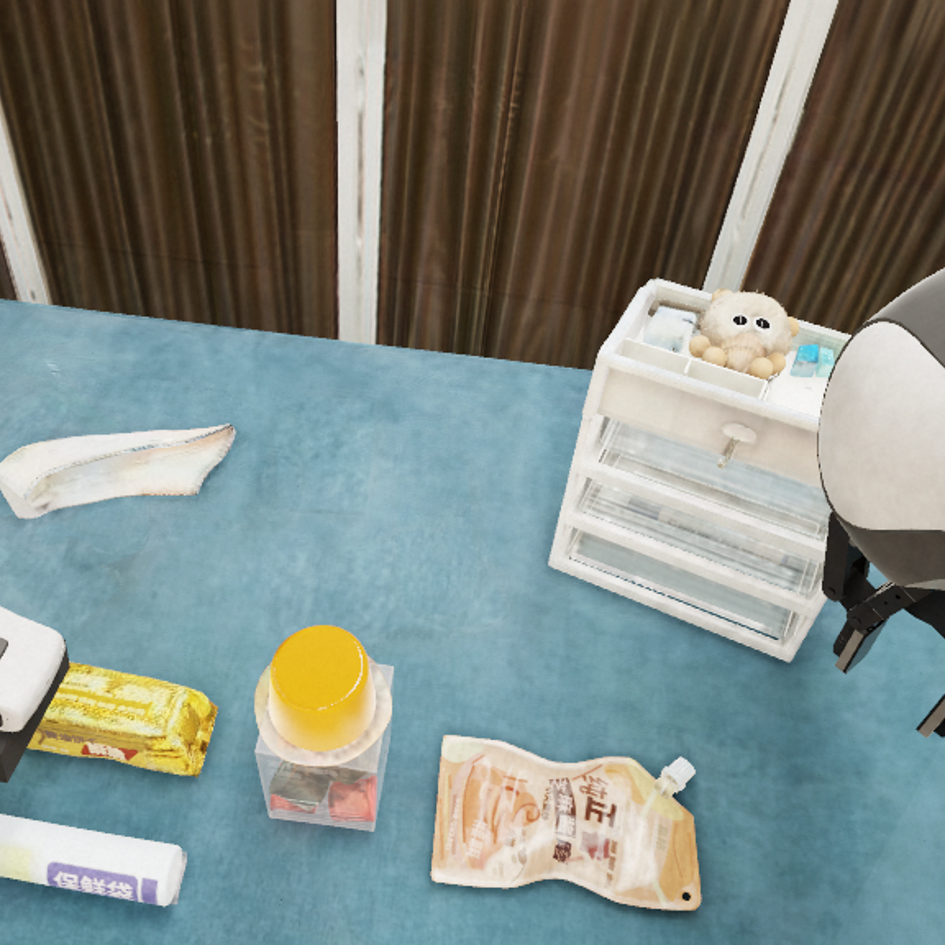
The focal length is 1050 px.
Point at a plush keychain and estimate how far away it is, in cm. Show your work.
Pixel: (750, 319)
Endpoints: (704, 315), (792, 350)
Span in pixels = √((792 - 704)² + (350 - 315)²) = 95 px
Physical span ≈ 7.0 cm
Depth = focal length × physical span / span in pixels = 1050 × 7.0 / 95 = 77.4 cm
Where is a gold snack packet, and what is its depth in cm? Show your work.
Pixel: (91, 704)
Endpoints: (116, 761), (131, 674)
Span in pixels = √((131 - 116)² + (761 - 674)²) = 88 px
Physical span ≈ 6.6 cm
Depth = focal length × physical span / span in pixels = 1050 × 6.6 / 88 = 78.8 cm
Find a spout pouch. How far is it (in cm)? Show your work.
Pixel: (499, 826)
Endpoints: (436, 807), (695, 839)
Span in pixels = √((695 - 436)² + (839 - 807)²) = 261 px
Physical span ≈ 18.7 cm
Depth = focal length × physical span / span in pixels = 1050 × 18.7 / 261 = 75.2 cm
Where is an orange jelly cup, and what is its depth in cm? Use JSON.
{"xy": [342, 691], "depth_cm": 65.6}
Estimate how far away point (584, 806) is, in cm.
76.1
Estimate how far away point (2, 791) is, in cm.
78.6
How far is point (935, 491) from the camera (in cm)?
28.8
